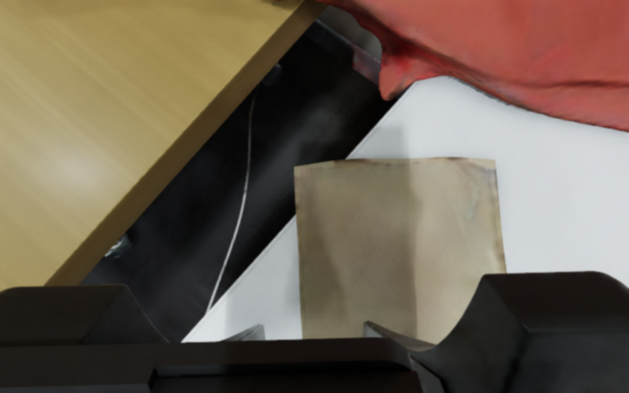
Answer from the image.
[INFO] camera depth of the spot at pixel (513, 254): 18.6 cm.
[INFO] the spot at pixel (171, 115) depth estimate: 20.5 cm.
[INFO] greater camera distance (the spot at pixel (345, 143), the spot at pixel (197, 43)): The spot at pixel (345, 143).
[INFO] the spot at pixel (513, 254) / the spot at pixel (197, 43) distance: 22.1 cm.
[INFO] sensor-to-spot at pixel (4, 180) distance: 19.9 cm.
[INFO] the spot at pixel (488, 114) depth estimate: 20.3 cm.
